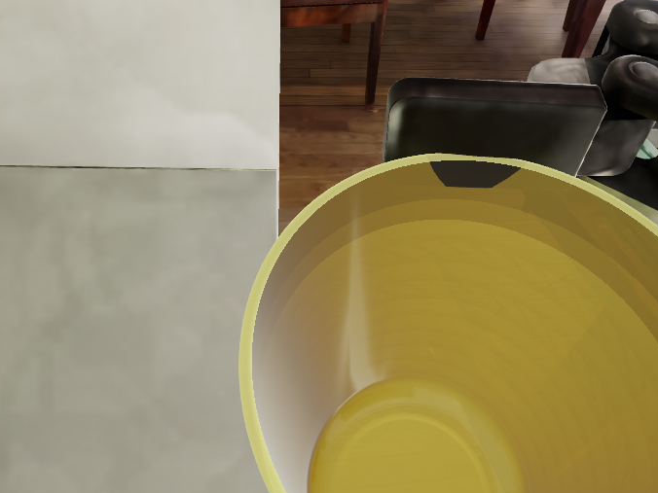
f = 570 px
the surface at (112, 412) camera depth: 211 millimetres
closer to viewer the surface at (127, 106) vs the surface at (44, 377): The surface at (44, 377)
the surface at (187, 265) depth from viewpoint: 250 millimetres
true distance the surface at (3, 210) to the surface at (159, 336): 99 millimetres
